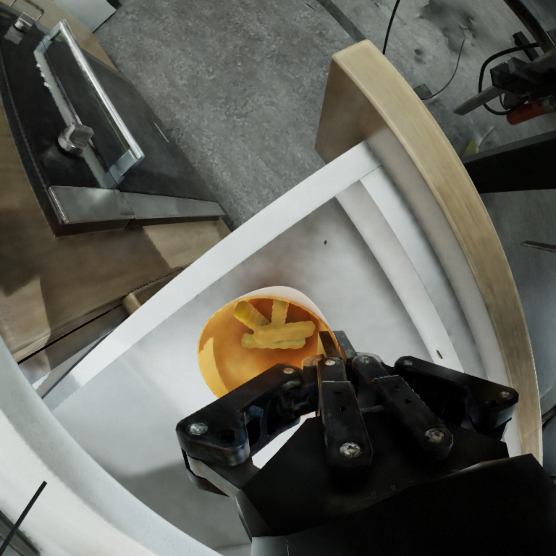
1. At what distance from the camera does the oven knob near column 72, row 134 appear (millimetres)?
About 232 millimeters.
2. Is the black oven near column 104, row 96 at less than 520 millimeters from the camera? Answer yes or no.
Yes.
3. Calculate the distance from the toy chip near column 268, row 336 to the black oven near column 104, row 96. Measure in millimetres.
About 433 millimeters.
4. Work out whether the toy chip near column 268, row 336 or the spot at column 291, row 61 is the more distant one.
The spot at column 291, row 61.
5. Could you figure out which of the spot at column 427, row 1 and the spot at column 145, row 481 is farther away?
The spot at column 427, row 1.
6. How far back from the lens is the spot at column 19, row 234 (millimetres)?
About 171 millimeters.
